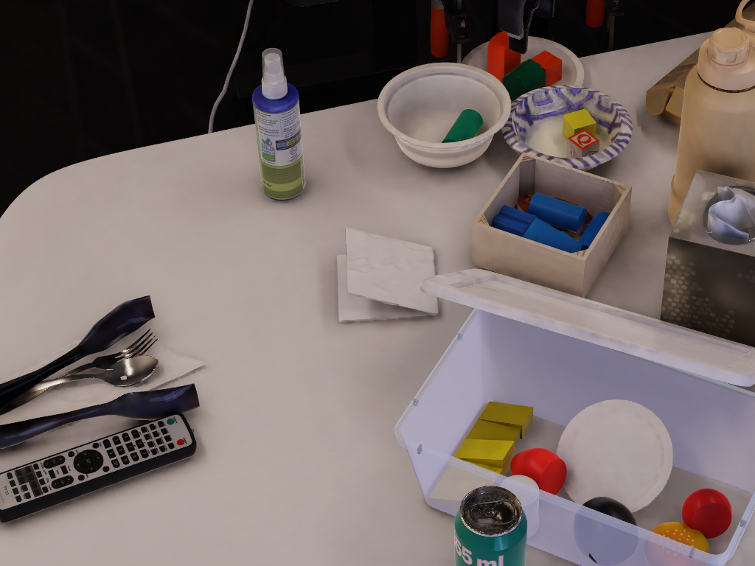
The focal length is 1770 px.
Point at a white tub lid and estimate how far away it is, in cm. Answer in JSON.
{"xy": [715, 359], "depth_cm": 171.4}
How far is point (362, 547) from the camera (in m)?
1.666
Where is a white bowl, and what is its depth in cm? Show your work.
Position in the image: (421, 96)
Endpoints: (398, 145), (493, 75)
Size in pixels = √((493 - 398)² + (145 - 75)²) = 118 px
Actual size ≈ 14.5 cm
Distance from the camera = focal length × actual size / size in pixels = 1770 × 14.5 / 118 = 217.5 cm
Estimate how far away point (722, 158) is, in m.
1.849
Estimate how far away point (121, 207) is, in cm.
202.0
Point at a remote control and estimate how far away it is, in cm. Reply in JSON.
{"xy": [147, 448], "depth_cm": 173.4}
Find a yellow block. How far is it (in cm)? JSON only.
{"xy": [488, 456], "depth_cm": 170.5}
